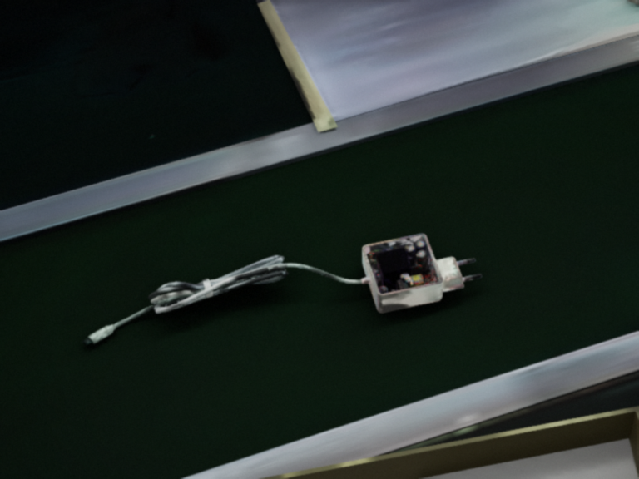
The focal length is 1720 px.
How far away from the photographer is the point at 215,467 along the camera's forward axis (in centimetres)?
140.8

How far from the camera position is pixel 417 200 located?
5.228 feet

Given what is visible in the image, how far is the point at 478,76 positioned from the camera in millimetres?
1684

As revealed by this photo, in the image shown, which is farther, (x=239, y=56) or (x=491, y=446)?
(x=239, y=56)

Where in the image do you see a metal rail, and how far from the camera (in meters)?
[472,100], 1.666 meters

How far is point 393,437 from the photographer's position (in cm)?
142.1

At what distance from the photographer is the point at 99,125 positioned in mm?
1660

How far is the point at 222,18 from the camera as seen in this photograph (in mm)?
1752

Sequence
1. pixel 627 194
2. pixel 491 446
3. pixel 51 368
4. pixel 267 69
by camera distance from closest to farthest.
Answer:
pixel 491 446 < pixel 51 368 < pixel 627 194 < pixel 267 69

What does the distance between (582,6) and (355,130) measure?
28.5 centimetres

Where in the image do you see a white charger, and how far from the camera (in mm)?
(390, 277), 1508 mm

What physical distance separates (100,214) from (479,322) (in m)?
0.36

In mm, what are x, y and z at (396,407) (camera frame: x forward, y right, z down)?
(1448, 65, 141)

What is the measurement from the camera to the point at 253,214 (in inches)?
62.55

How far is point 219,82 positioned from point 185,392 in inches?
14.41

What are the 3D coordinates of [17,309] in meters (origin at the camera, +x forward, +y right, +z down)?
(1.525, -0.267, 0.062)

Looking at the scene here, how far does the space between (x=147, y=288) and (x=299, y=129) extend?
0.750 feet

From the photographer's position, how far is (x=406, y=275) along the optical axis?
1.51 metres

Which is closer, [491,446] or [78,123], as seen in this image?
[491,446]
